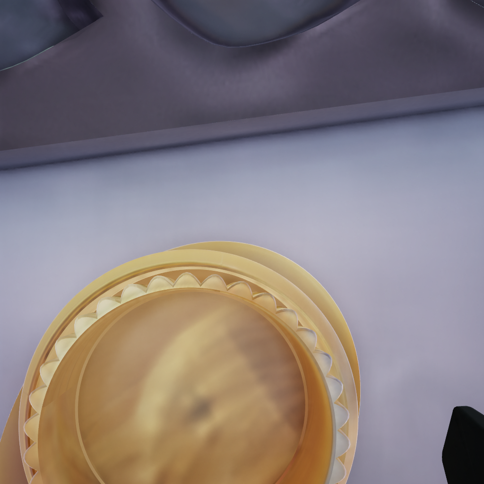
In the plane perpendicular to the gripper's axis, the tool must move to align with the spot at pixel <327, 385> by 23 mm to the right and 1 mm up.
In the plane perpendicular to the gripper's axis, the tool must move to align with the spot at pixel <141, 273> by 18 mm to the left and 17 mm up.
In the plane perpendicular to the gripper's axis, the tool must move to align with the spot at pixel <170, 39> by 16 mm to the left and 58 mm up.
